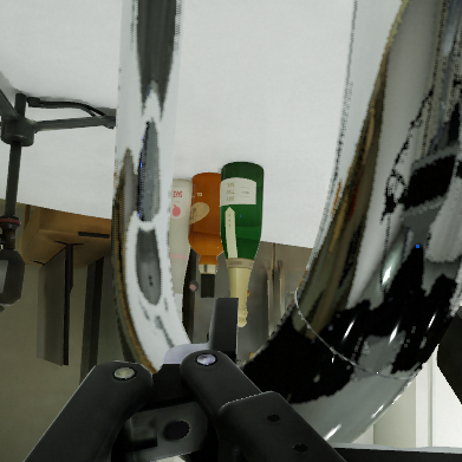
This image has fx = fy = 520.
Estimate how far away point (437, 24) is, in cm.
9.8
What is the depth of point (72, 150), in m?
0.974
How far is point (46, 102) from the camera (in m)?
0.756
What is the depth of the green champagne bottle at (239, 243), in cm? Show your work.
Real size: about 7.1 cm
Edge pixels: (222, 243), (258, 244)
Size in the image = sqrt((258 - 222)^2 + (244 - 243)^2) = 36 px
Depth = focal length * real size / size in the image = 520 * 7.1 / 36 = 102.6 cm
